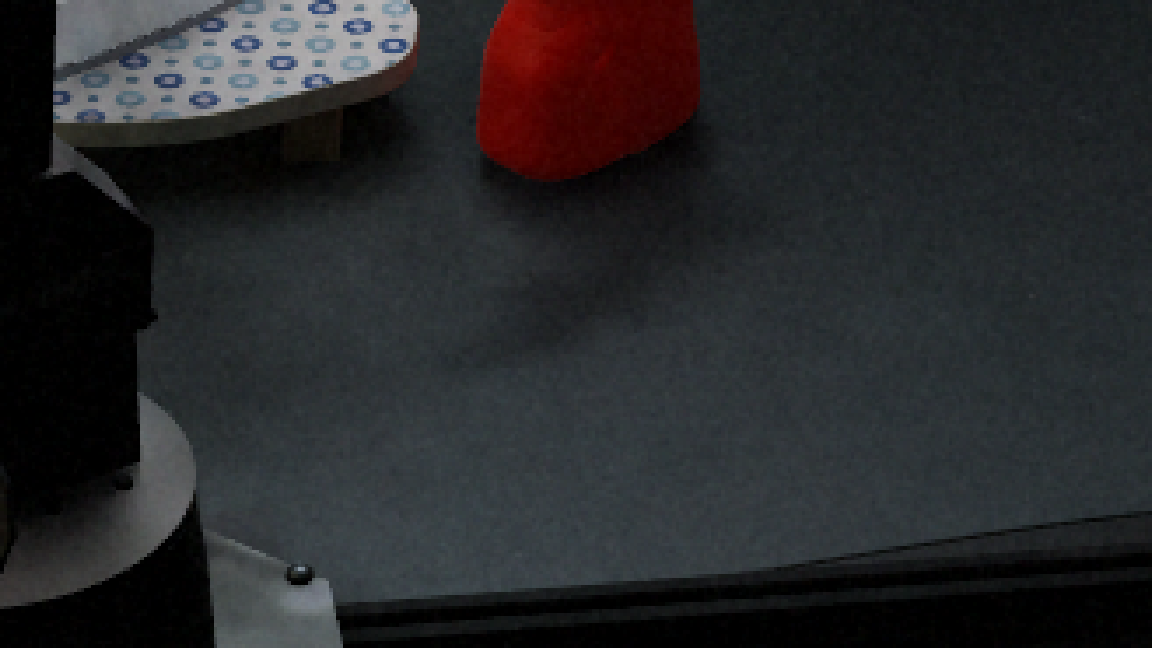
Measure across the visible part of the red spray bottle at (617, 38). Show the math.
Physical span ≈ 6.8 cm
Endpoints: (490, 35), (696, 41)
Span in the image = √((696 − 490)² + (41 − 35)²) = 206 px
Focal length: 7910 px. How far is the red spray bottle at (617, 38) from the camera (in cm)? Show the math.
Depth = focal length × physical span / span in the image = 7910 × 6.8 / 206 = 261.1 cm
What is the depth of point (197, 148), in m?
2.50
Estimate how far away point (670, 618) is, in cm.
225.3
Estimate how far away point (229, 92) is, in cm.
246.2
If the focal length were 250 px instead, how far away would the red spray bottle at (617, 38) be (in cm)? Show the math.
Depth = focal length × physical span / span in the image = 250 × 6.8 / 206 = 8.3 cm
